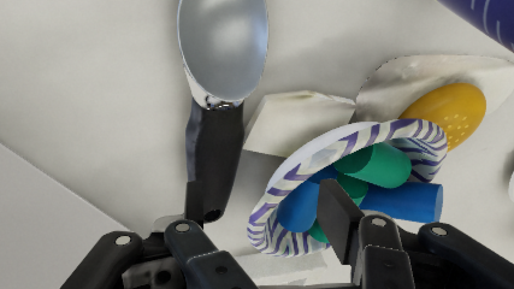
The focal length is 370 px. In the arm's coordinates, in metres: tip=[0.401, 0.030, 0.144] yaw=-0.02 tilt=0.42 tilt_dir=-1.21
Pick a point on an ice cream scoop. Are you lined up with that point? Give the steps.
Ice cream scoop: pixel (217, 31)
Going straight down, the gripper lands at: (233, 124)
Gap right in the picture ≈ -0.007 m
Gap up in the picture ≈ 0.046 m
Picture right, in the arm's axes = (cos(yaw), sin(yaw)) = (cos(-0.02), sin(-0.02)) = (1.000, -0.020)
Picture up, in the arm's axes = (-sin(yaw), cos(yaw)) = (0.020, 1.000)
Move = gap right × picture right + gap up × picture up = -0.007 × (1.000, -0.020) + 0.046 × (0.020, 1.000) = (-0.006, 0.046) m
Goal = tip + move = (0.401, 0.030) + (-0.006, 0.046) = (0.395, 0.076) m
Length of the move = √((-0.006)² + 0.046²) = 0.046 m
Lined up (within 0.02 m)? 0.046 ≥ 0.02, so no
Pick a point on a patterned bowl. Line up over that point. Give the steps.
Patterned bowl: pixel (420, 146)
Going straight down, the gripper lands at: (233, 124)
Gap right in the picture ≈ 0.131 m
Gap up in the picture ≈ -0.030 m
Picture right, in the arm's axes = (cos(yaw), sin(yaw)) = (cos(-0.02), sin(-0.02)) = (1.000, -0.020)
Picture up, in the arm's axes = (-sin(yaw), cos(yaw)) = (0.020, 1.000)
Move = gap right × picture right + gap up × picture up = 0.131 × (1.000, -0.020) + (-0.030) × (0.020, 1.000) = (0.130, -0.033) m
Goal = tip + move = (0.401, 0.030) + (0.130, -0.033) = (0.531, -0.003) m
Length of the move = √(0.130² + (-0.033)²) = 0.134 m
Lined up before moving (within 0.02 m)? 0.134 ≥ 0.02, so no
